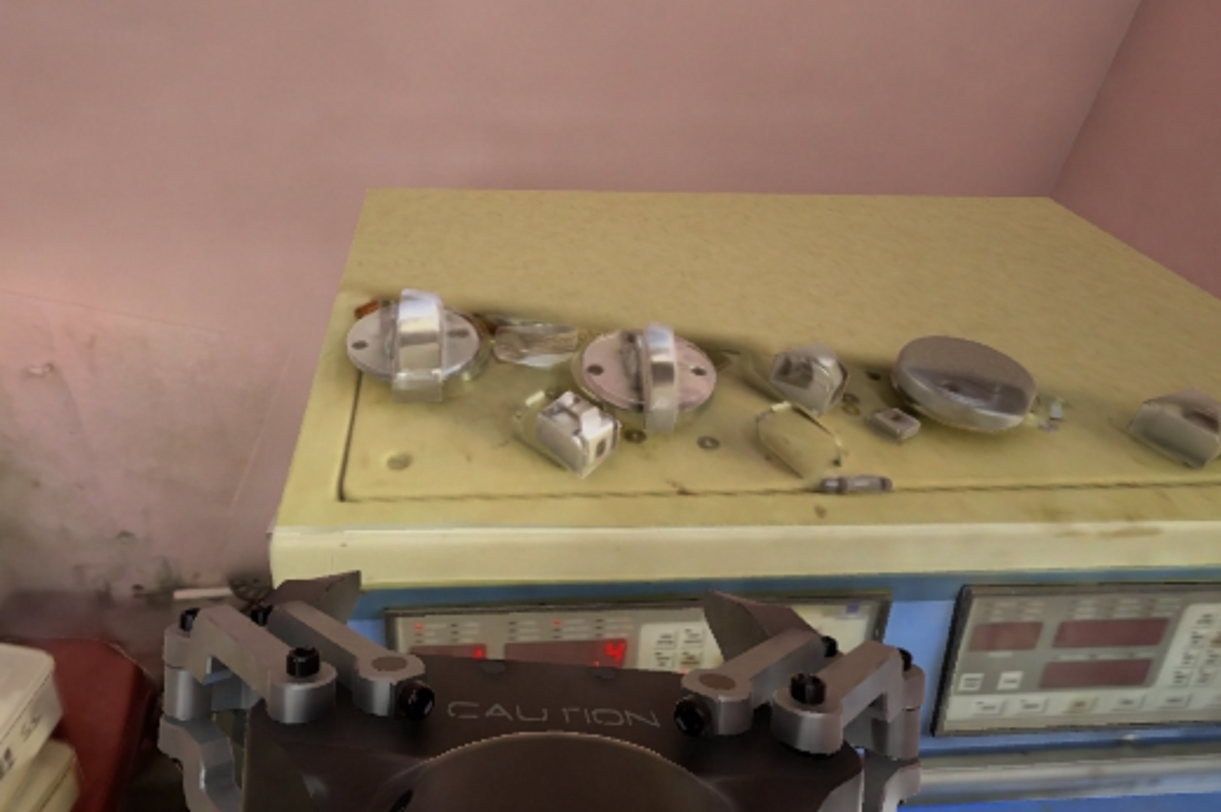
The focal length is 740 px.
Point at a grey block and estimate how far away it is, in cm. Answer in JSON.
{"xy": [808, 367], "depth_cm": 42.4}
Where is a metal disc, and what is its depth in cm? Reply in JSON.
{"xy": [999, 393], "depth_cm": 40.6}
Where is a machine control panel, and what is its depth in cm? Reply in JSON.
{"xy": [1123, 677], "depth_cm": 41.1}
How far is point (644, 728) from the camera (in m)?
0.11
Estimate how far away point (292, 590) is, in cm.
17.6
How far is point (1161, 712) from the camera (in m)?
0.42
